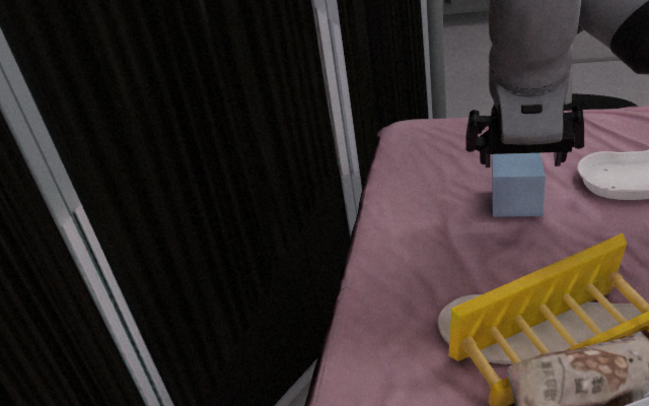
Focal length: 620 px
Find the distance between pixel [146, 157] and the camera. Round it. 107 cm
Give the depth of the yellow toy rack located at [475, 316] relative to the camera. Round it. 64 cm
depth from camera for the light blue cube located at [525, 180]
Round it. 86 cm
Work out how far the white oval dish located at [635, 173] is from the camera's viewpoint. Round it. 93 cm
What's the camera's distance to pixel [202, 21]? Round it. 108 cm
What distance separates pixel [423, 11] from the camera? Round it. 202 cm
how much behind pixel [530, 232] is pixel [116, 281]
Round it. 23 cm
